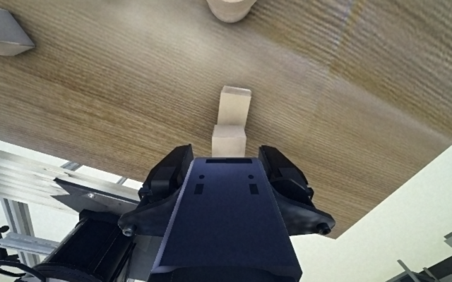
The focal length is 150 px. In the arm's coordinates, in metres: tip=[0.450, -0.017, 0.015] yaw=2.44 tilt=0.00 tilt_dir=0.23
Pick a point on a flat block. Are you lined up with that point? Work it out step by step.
Flat block: at (228, 109)
Going straight down, the gripper lands at: (226, 152)
Gap right in the image ≈ 0.002 m
Gap up in the image ≈ 0.032 m
Image right, in the arm's axes = (cos(yaw), sin(yaw)) = (cos(2.44), sin(2.44)) = (-0.764, 0.645)
Image up, in the arm's axes = (-sin(yaw), cos(yaw)) = (-0.645, -0.764)
Move = gap right × image right + gap up × image up = 0.002 × (-0.764, 0.645) + 0.032 × (-0.645, -0.764) = (-0.022, -0.023) m
Goal = tip + move = (0.450, -0.017) + (-0.022, -0.023) = (0.428, -0.040) m
Length of the move = √((-0.022)² + (-0.023)²) = 0.032 m
Lined up (within 0.02 m)? 0.032 ≥ 0.02, so no
